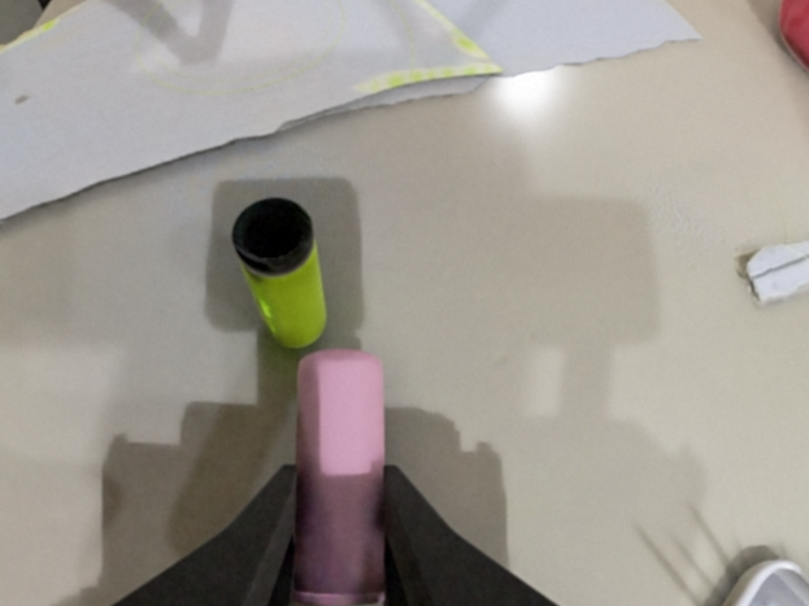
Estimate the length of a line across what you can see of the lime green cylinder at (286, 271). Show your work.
True size: about 1.6 cm
Endpoints: (248, 284), (318, 261)
Apparent size = sqrt((318 - 248)^2 + (284 - 261)^2) = 74 px
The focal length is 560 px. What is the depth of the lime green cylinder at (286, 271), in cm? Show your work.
Distance from the camera = focal length * true size / apparent size = 560 * 1.6 / 74 = 12.1 cm
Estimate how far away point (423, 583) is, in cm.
6.2
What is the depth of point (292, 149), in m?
0.186
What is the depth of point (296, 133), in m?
0.189
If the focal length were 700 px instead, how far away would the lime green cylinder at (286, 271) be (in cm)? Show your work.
Distance from the camera = focal length * true size / apparent size = 700 * 1.6 / 74 = 15.1 cm
